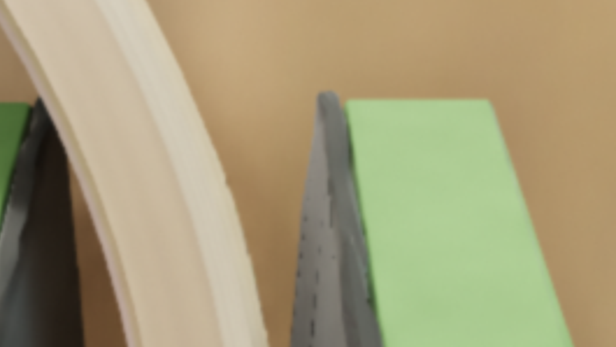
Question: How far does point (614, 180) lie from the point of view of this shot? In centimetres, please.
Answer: 11.4 cm

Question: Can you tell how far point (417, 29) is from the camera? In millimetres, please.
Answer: 114 mm

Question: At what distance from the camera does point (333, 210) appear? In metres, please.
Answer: 0.061 m

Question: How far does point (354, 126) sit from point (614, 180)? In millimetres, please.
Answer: 52 mm

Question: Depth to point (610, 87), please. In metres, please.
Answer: 0.115 m

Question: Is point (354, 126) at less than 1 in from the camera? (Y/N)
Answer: N

